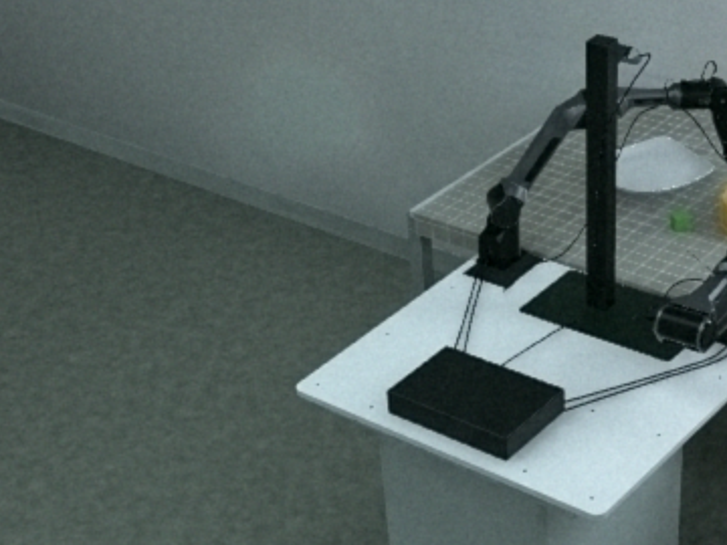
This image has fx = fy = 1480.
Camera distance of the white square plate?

3.48 m

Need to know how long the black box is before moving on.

0.29 m

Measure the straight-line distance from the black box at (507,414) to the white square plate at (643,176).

1.05 m

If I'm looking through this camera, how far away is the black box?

2.71 m

